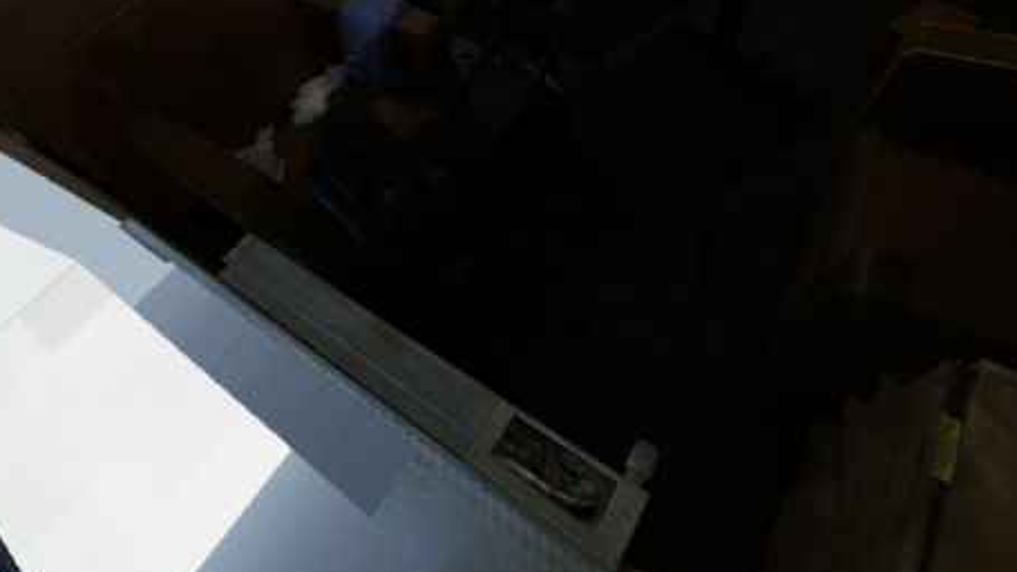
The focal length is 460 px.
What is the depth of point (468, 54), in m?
2.263
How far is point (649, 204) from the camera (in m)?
1.718
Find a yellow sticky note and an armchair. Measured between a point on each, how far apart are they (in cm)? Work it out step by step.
Yellow sticky note: at (944, 452), depth ≈ 60.5 cm
Armchair: at (202, 68), depth ≈ 137.5 cm
Offset in the image plane ≈ 173.4 cm
Depth offset = 137.5 − 60.5 = 77.0 cm
Total distance = √(offset in the image plane² + depth offset²) = √(173.4² + 77.0²) = 189.7 cm
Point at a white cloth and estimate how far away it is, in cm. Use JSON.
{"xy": [309, 92], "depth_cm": 157.5}
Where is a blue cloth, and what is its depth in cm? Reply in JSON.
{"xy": [365, 27], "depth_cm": 137.9}
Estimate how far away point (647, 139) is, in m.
1.884
